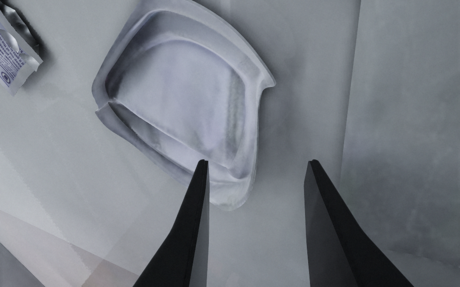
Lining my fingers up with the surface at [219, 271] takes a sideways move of 17 millimeters left.
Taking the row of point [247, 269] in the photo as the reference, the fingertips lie above it.
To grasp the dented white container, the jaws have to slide left.
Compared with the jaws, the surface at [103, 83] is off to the left.
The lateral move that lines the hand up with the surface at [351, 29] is 28 millimeters right.
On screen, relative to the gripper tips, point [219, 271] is lower.
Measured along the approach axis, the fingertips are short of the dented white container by 37 millimeters.
